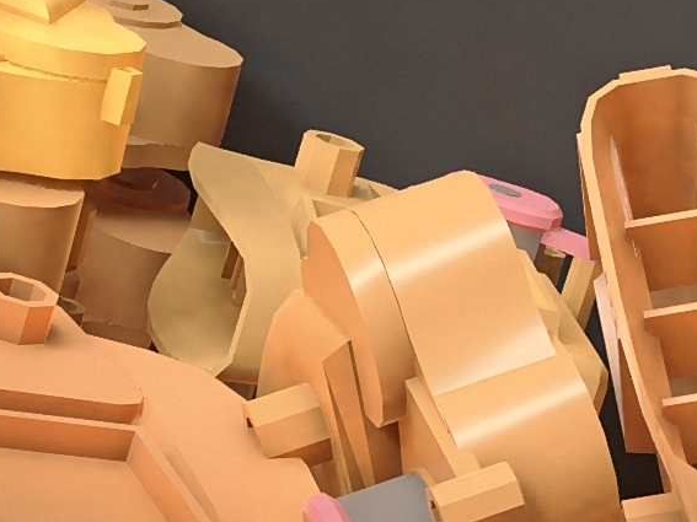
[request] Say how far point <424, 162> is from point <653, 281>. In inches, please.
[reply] 3.5 inches
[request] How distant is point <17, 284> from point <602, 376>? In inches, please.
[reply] 4.1 inches
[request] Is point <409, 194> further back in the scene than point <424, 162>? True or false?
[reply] False
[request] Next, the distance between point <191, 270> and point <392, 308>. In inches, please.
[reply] 6.3 inches
